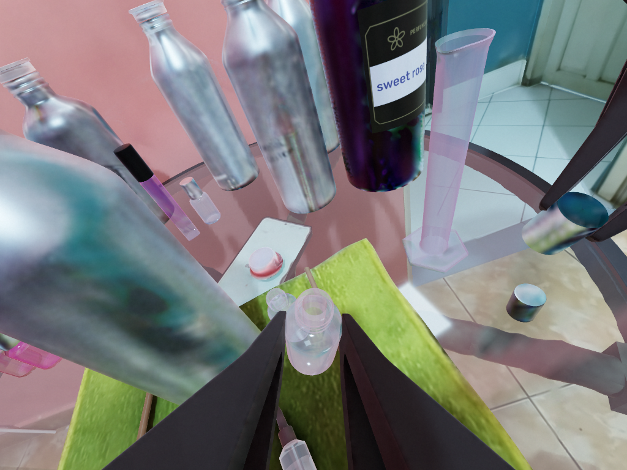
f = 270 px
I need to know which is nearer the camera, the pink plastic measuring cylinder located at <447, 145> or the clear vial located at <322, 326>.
the clear vial
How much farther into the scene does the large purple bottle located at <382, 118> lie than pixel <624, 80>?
0.161 m
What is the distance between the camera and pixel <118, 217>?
0.093 m
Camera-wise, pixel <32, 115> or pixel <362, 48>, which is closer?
pixel <362, 48>
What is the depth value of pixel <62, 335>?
0.090 m
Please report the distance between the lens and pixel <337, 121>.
0.274 m
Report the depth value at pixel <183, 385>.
0.134 m
